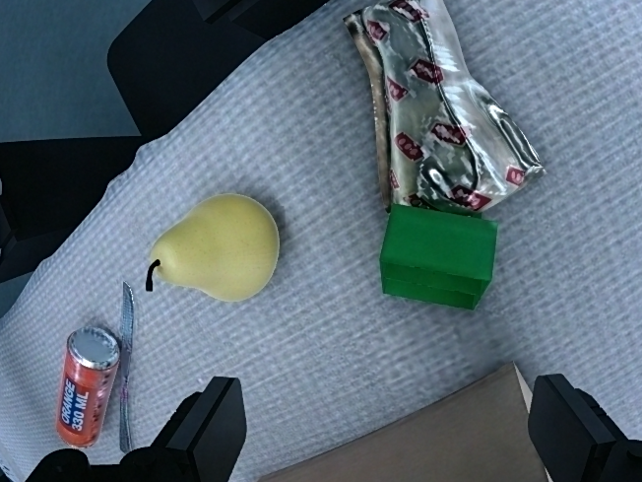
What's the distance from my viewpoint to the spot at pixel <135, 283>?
about 37.5cm

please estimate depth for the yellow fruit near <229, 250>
about 26.0cm

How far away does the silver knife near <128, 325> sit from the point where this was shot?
about 38.7cm

